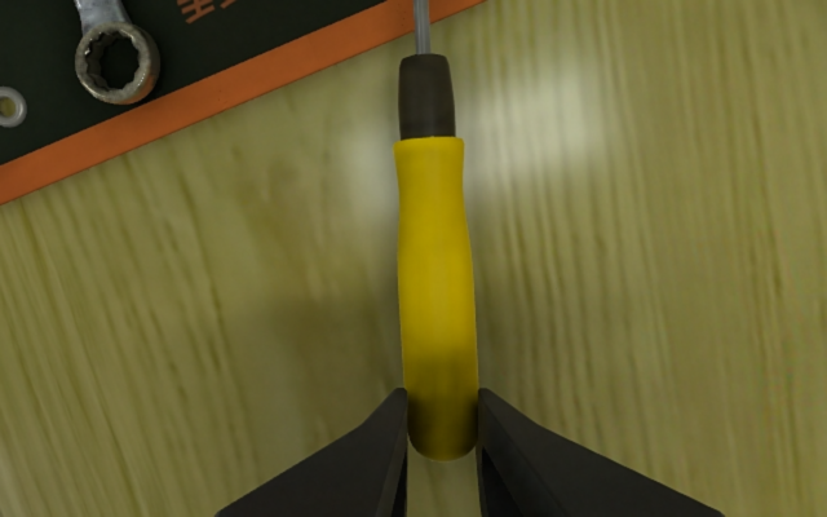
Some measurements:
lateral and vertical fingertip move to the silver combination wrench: left by 0.089 m, up by 0.088 m
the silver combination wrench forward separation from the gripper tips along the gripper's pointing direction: 0.051 m
